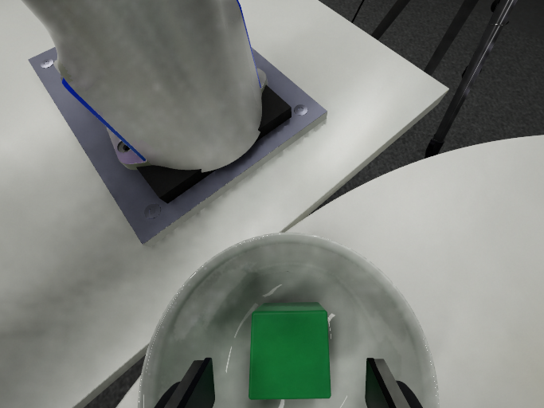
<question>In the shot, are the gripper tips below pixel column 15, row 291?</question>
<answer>Yep</answer>
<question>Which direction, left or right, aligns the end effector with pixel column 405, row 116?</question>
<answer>Right</answer>
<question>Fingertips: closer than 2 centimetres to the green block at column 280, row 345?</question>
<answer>Nope</answer>
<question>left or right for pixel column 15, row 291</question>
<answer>Left</answer>
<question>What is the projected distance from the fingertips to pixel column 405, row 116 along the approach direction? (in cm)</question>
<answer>~19.2 centimetres</answer>
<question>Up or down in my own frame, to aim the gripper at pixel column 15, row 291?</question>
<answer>Down</answer>
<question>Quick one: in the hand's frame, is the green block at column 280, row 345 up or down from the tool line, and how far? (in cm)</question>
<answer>Down: 1.5 centimetres</answer>
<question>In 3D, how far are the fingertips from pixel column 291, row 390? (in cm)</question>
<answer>~4.5 centimetres</answer>
